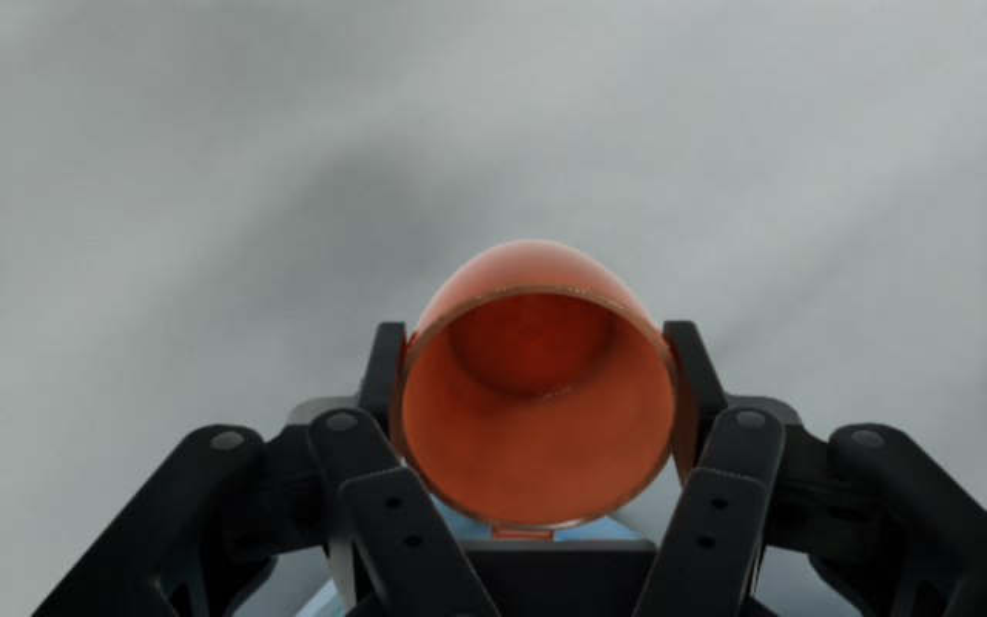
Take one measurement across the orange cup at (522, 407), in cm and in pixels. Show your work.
Real size ≈ 6.0 cm
Edge pixels: (434, 496), (635, 295)
Size in the image = √((635 − 434)² + (496 − 295)²) = 284 px
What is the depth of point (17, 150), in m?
0.311
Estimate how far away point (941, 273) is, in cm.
32.9
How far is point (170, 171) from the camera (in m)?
0.314
